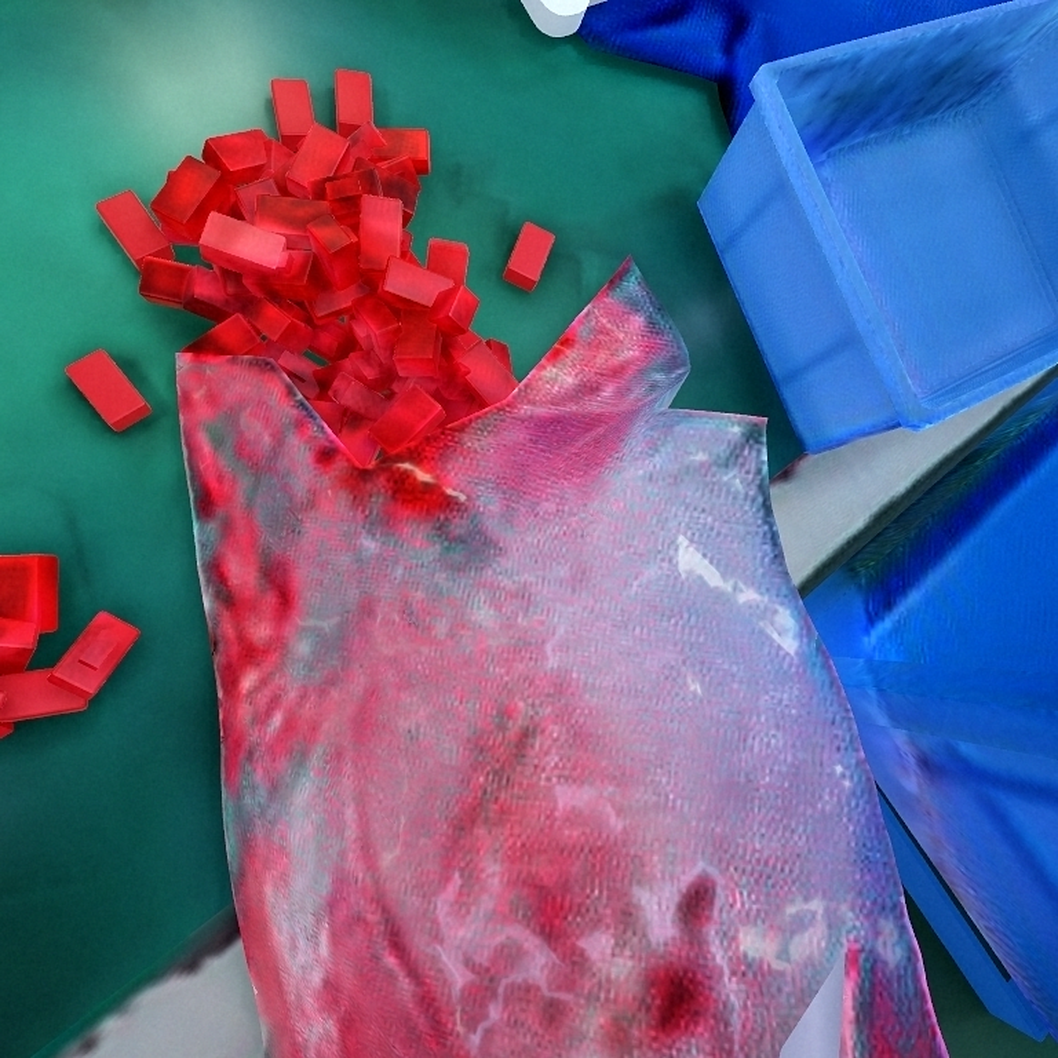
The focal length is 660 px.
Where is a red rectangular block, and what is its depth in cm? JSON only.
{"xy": [126, 212], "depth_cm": 20.1}
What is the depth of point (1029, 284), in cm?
31.3
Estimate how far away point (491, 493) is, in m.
0.17
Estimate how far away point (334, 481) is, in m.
0.17
